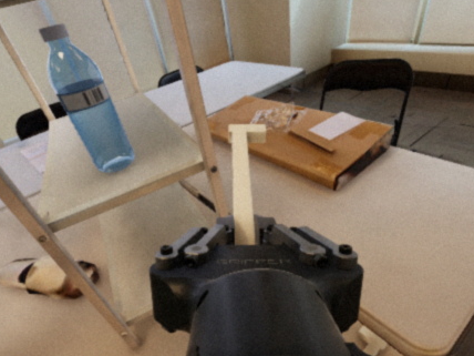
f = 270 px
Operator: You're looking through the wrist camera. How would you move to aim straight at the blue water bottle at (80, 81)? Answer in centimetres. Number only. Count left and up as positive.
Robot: (19.8, 13.1)
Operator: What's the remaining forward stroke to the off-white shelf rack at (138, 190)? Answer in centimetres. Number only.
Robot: 14.7
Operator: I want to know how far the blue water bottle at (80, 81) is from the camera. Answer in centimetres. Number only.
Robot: 34.0
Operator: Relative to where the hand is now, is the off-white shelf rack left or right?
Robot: left
